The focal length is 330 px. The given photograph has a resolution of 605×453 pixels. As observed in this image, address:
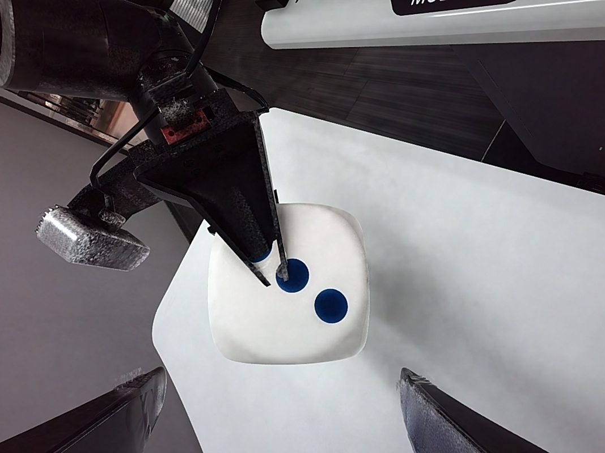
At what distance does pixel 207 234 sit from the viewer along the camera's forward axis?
1.919 feet

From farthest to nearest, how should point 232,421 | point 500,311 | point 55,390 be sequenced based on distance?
point 55,390
point 232,421
point 500,311

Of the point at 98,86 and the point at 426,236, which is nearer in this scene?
the point at 98,86

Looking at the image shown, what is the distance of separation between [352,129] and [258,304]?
0.301 m

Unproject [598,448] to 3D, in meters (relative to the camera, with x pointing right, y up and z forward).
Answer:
(0.166, -0.124, 0.185)

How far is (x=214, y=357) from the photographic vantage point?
46.3 centimetres

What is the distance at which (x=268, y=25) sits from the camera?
0.474 metres

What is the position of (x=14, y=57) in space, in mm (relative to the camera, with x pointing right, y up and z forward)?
(-137, 81, 162)

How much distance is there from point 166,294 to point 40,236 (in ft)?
1.567

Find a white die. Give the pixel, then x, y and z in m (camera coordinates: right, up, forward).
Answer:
(310, 333), at (0.004, -0.051, 0.160)

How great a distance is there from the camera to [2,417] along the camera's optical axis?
0.656 metres

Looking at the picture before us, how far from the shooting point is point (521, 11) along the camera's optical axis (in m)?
0.211

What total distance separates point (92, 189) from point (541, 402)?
0.985ft

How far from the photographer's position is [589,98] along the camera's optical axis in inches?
17.67

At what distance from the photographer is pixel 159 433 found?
79.4 centimetres

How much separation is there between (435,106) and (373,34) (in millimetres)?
932

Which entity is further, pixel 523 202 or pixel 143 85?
pixel 523 202

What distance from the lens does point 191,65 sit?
158 millimetres
